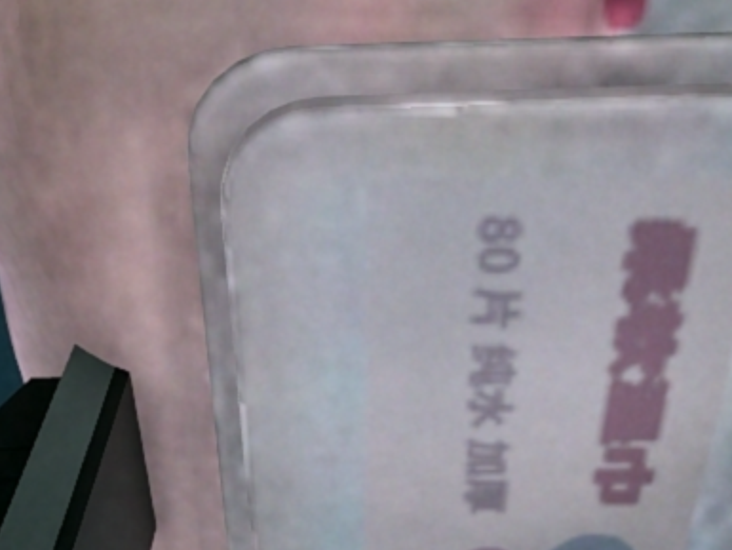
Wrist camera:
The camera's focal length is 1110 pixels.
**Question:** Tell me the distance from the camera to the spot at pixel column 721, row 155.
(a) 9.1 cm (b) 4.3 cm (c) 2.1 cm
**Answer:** a

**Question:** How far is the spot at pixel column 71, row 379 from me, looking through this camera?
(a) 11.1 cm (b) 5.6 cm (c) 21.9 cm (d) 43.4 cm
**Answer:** a

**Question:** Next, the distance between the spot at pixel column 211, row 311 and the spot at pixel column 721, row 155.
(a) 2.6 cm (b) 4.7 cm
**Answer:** b

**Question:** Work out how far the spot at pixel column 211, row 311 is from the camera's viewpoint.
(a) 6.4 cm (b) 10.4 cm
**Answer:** b

